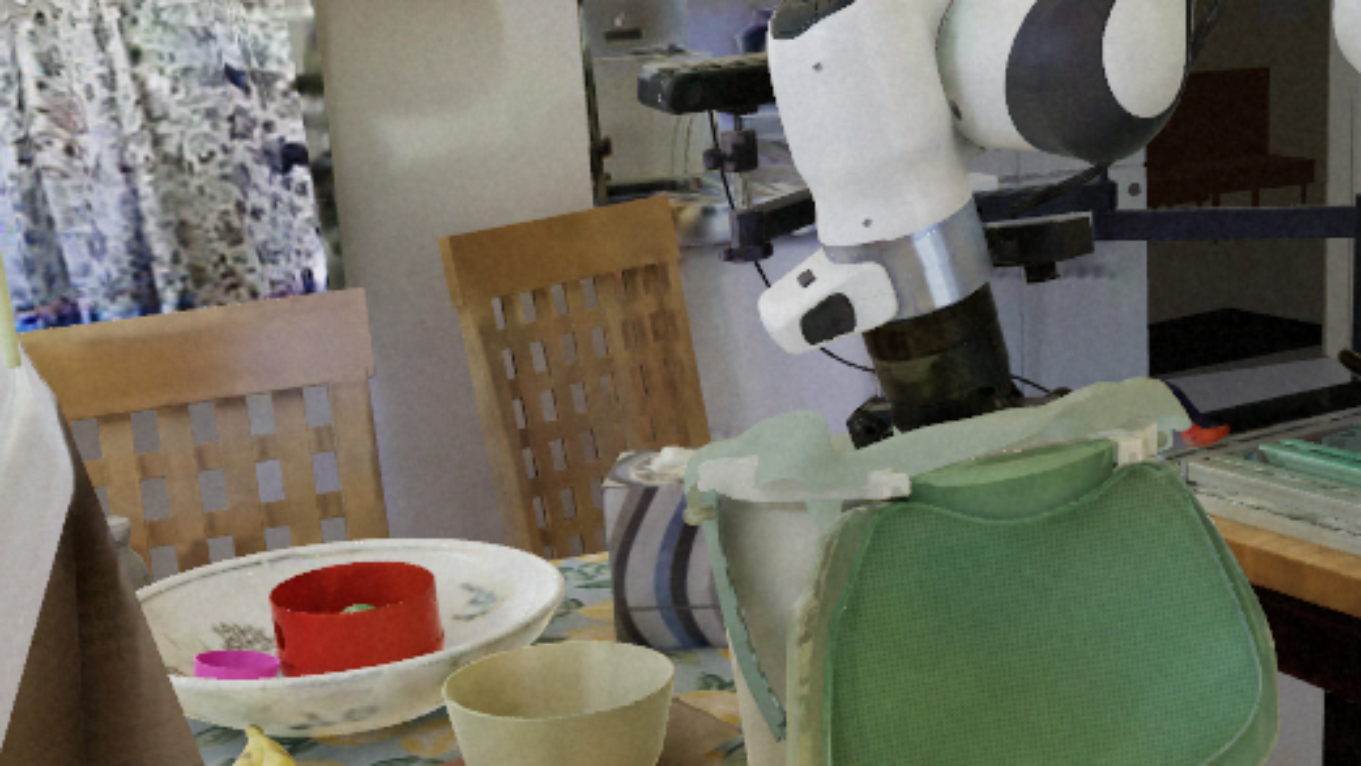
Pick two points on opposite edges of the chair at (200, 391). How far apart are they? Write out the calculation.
Real size ≈ 22.2 cm
Edges: (190, 311), (220, 535)
Size in pixels = sqrt((220 - 190)^2 + (535 - 311)^2) = 226 px
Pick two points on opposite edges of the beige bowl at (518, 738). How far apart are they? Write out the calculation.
Real size ≈ 13.1 cm
Edges: (452, 721), (666, 721)
Size in pixels = 666 - 452 = 214 px
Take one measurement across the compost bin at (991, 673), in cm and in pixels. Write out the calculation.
Real size ≈ 29.8 cm
Edges: (736, 696), (1274, 644)
Size in pixels = sqrt((1274 - 736)^2 + (696 - 644)^2) = 541 px
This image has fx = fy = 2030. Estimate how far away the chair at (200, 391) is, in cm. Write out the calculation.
Distance from the camera = focal length * real size / size in pixels = 2030 * 22.2 / 226 = 199.4 cm
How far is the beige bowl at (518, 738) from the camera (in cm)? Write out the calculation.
Distance from the camera = focal length * real size / size in pixels = 2030 * 13.1 / 214 = 124.3 cm
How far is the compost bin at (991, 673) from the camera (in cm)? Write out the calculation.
Distance from the camera = focal length * real size / size in pixels = 2030 * 29.8 / 541 = 111.8 cm
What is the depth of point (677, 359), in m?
2.749
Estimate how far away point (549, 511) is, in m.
2.595
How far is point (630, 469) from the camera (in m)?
1.538
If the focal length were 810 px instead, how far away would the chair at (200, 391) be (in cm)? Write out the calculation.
Distance from the camera = focal length * real size / size in pixels = 810 * 22.2 / 226 = 79.6 cm
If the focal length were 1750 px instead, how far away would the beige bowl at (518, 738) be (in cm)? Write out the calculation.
Distance from the camera = focal length * real size / size in pixels = 1750 * 13.1 / 214 = 107.1 cm
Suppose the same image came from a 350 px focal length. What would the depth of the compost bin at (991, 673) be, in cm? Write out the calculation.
Distance from the camera = focal length * real size / size in pixels = 350 * 29.8 / 541 = 19.3 cm
